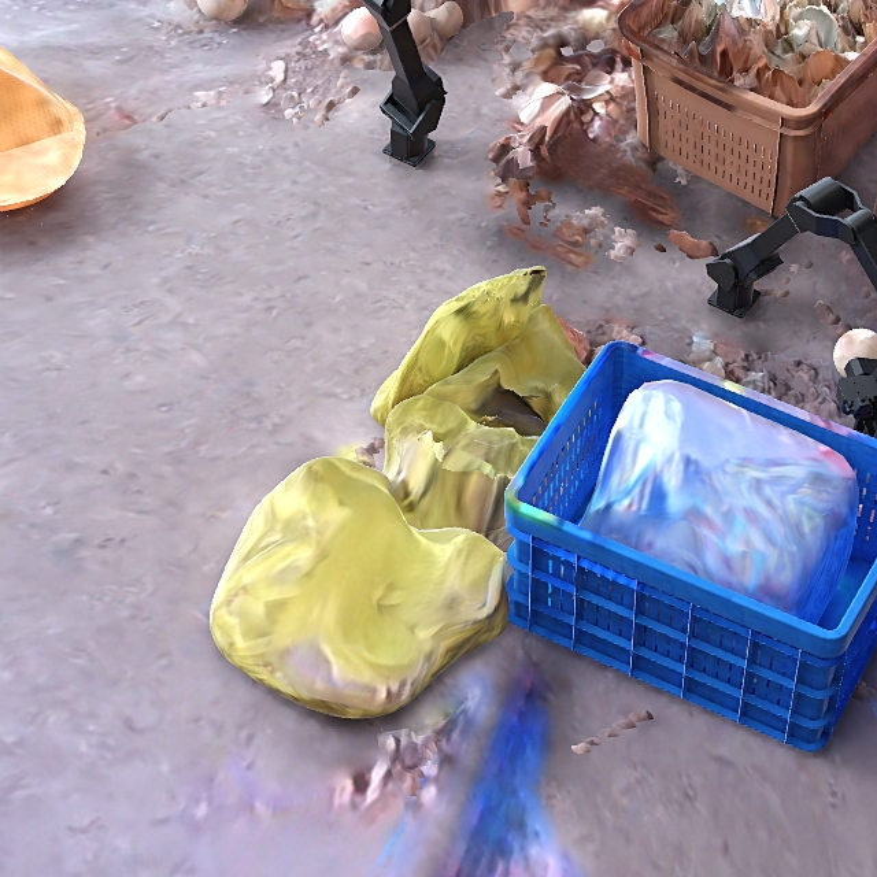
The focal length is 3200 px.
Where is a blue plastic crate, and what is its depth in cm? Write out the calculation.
Position in the image: (629, 572)
Endpoints: (643, 680), (767, 396)
Size in the image = sqrt((767 - 643)**2 + (680 - 396)**2) = 310 px
Actual size ~ 44.1 cm
Depth = focal length * actual size / size in the image = 3200 * 44.1 / 310 = 455.2 cm
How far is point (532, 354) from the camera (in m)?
4.85
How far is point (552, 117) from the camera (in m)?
5.26
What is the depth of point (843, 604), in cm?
463.7
